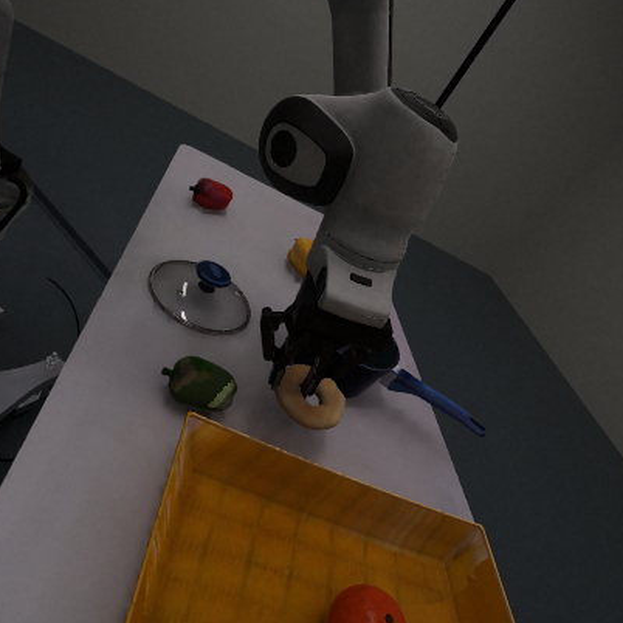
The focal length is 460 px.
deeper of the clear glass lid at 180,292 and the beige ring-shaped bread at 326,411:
The clear glass lid
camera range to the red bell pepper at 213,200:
933mm
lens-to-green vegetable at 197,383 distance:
517mm
